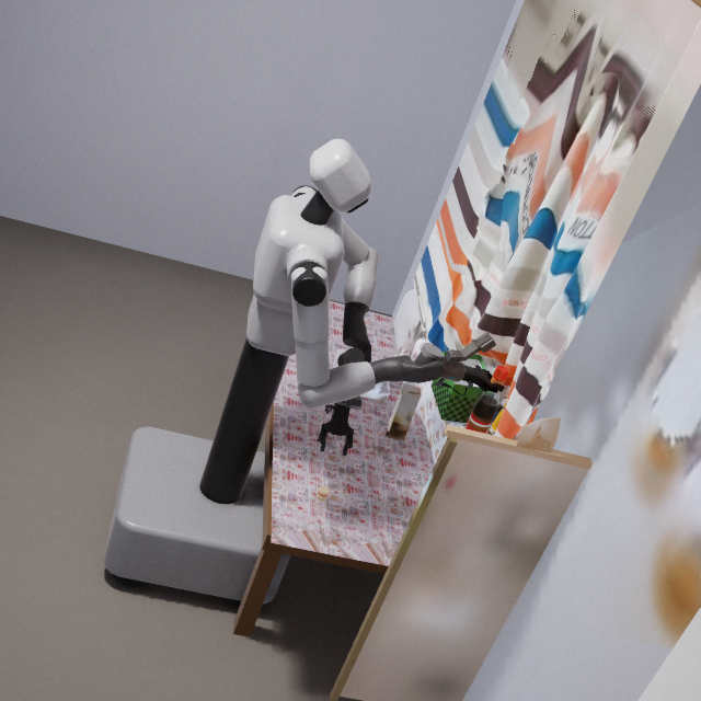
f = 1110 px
Is the camera more than 8m away from the clear cooking wine bottle at pixel (x=402, y=404)?
(A) Yes
(B) No
Answer: (B)
What is the direct line distance between point (x=282, y=175) and the clear cooking wine bottle at pixel (x=402, y=404)?
(A) 3.51m
(B) 7.25m
(C) 1.70m
(D) 14.97m
Answer: (C)
If I drew a straight line from point (x=284, y=616) to point (x=221, y=592), how long would it be?
(A) 0.11m
(B) 0.47m
(C) 0.22m
Answer: (C)
